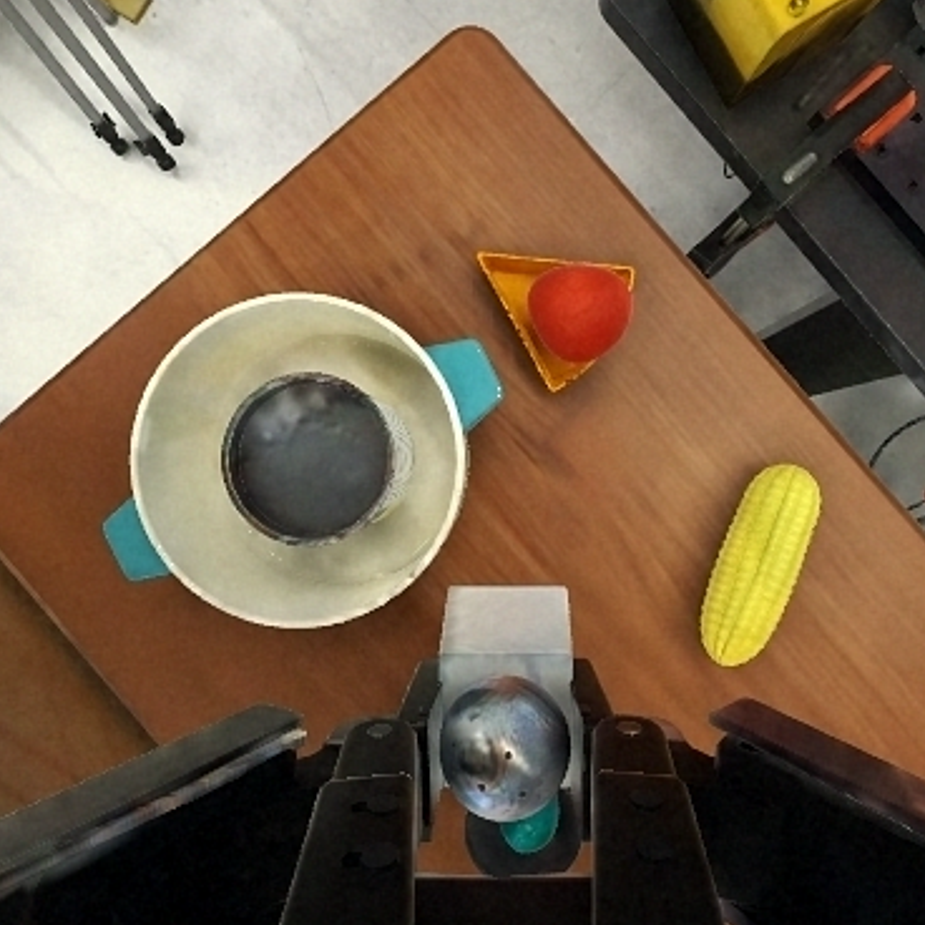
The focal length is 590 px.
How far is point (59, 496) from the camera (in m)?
0.284
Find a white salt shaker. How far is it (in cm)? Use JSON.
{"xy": [493, 684], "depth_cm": 11.4}
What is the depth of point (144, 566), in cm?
22.6
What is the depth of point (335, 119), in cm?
103.8
